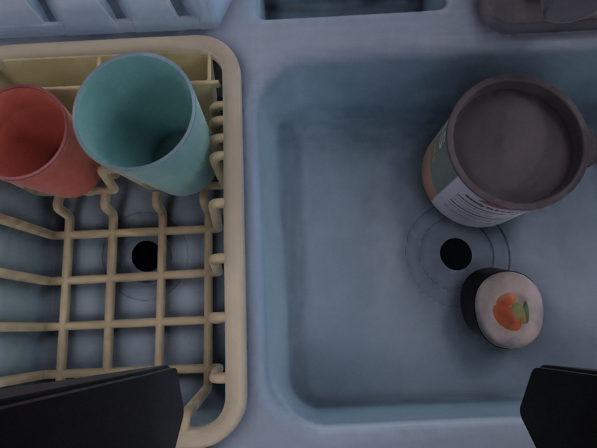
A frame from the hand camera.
the sushi roll at pixel <518, 319> z-depth (centimeters): 22.8
distance from the sushi roll at pixel <518, 319> to the yellow dish rack at pixel <47, 67> (centimeters): 26.0
the green cup at pixel <132, 116> range from camera (centimeters): 22.9
depth reading for the yellow dish rack at pixel <47, 67> (centimeters): 23.7
real distance the green cup at pixel <132, 116> to pixel <297, 54> (centimeters): 8.5
